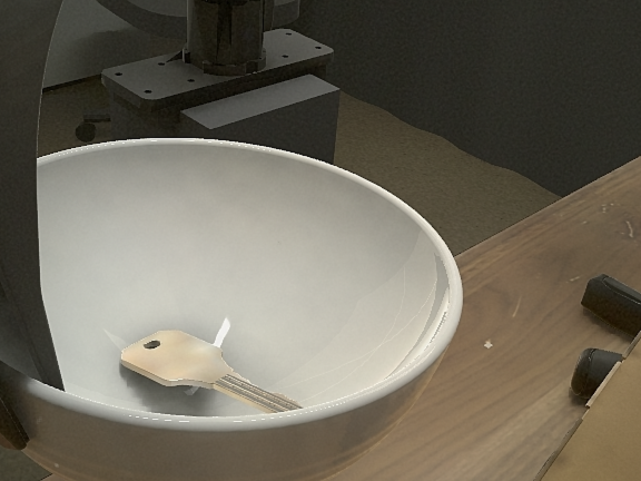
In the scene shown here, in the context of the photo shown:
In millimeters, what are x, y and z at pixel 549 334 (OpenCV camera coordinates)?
(126, 52, 463)

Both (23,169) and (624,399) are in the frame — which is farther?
(624,399)

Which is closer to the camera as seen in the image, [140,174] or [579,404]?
[140,174]

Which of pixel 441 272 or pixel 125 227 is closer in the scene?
pixel 441 272

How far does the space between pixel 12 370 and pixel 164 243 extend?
11.3cm

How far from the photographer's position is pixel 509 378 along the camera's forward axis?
430 millimetres

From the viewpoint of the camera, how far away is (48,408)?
17.7 cm

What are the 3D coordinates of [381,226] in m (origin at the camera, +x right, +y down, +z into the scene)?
(0.020, -0.005, 0.276)

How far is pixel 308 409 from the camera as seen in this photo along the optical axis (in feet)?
0.594

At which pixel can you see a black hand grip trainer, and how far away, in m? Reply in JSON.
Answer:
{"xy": [634, 315], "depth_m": 0.454}

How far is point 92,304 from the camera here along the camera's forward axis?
0.269m

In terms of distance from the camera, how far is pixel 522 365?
439 millimetres

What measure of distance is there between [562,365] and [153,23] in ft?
5.743

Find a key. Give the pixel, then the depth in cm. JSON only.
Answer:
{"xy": [165, 362], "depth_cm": 25.7}

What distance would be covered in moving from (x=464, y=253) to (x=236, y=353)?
0.904 feet

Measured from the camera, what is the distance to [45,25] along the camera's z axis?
0.130 metres

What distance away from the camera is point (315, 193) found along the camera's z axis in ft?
0.956

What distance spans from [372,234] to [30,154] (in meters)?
0.145

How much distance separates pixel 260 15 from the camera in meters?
0.686
